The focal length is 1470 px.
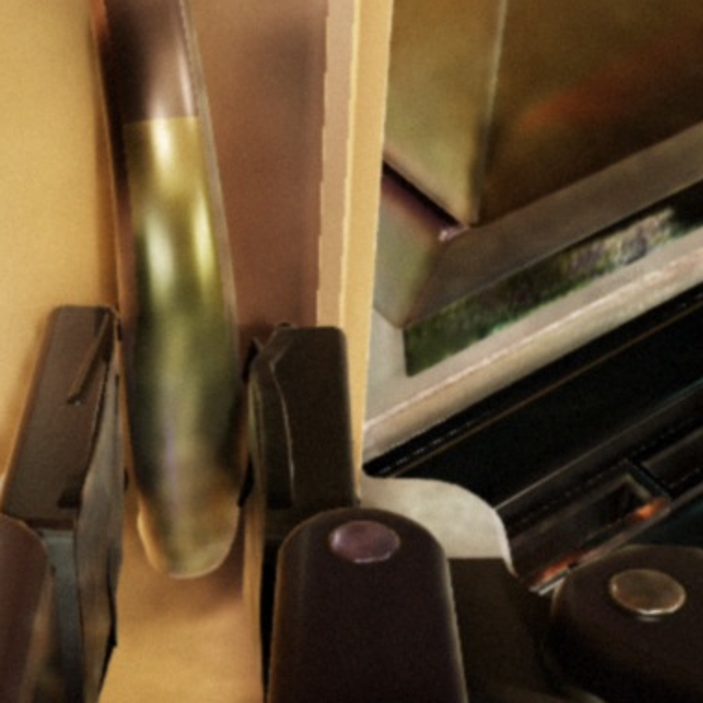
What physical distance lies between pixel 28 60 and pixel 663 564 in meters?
0.07

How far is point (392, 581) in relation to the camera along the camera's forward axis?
0.10 m

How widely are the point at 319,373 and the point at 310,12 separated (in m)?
0.03

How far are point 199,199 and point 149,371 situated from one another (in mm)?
17

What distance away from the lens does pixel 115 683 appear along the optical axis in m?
0.20

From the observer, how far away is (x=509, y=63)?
0.24 meters

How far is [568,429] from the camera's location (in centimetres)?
92.4

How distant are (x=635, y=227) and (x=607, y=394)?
15.3 cm

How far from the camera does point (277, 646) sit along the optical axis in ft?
0.30

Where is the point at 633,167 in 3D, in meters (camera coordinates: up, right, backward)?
(0.038, 0.059, -0.309)

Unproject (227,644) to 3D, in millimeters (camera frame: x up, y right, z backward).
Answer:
(-40, -17, -201)

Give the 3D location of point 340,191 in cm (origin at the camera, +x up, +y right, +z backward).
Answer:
(1.7, -0.1, -15.4)

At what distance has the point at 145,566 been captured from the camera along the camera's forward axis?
185 mm

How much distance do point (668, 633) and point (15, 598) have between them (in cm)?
4.2

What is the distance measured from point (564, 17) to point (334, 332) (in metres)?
0.12

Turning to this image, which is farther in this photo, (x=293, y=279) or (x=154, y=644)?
(x=154, y=644)

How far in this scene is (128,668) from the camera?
20.0 cm

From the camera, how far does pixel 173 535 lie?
0.486 feet

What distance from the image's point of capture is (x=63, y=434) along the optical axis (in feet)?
0.39
